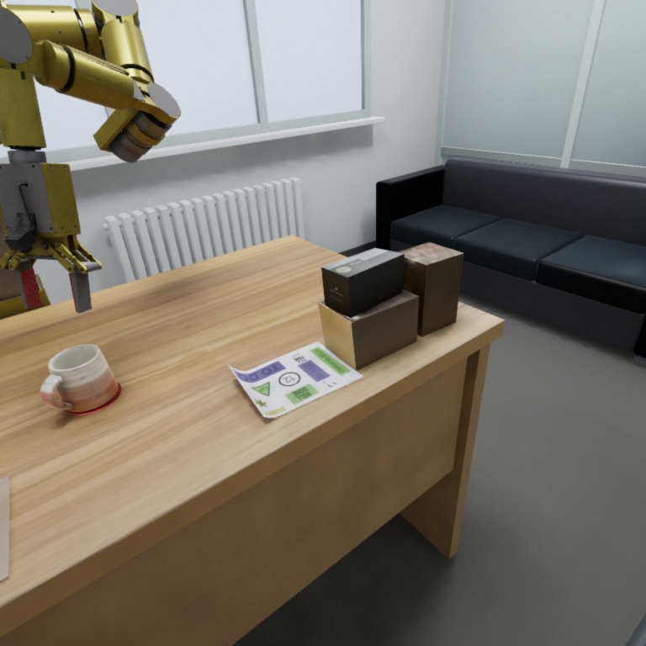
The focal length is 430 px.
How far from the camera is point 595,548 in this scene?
4.049ft

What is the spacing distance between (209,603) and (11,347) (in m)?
0.62

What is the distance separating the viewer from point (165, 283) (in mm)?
1105

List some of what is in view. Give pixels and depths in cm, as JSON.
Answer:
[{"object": "black box", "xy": [362, 292], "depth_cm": 69.7}, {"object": "white printed leaflet", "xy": [307, 378], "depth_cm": 72.0}]

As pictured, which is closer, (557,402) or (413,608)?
(413,608)

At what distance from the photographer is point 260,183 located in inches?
96.12

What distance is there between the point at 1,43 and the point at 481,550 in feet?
4.91

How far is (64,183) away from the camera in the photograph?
1.898 feet

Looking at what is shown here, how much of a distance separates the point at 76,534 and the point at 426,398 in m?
0.62

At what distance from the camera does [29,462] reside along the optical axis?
598 millimetres

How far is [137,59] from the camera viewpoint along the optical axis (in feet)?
2.77

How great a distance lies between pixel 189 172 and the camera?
7.159ft

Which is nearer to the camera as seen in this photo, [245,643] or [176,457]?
[176,457]

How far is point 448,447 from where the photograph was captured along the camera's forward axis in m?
1.02

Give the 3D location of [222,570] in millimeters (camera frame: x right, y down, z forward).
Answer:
(-158, 389, 679)

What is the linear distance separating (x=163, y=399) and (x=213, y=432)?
5.05 inches

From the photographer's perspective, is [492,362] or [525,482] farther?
[492,362]

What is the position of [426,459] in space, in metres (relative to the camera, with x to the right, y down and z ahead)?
(0.230, 0.306, 0.966)
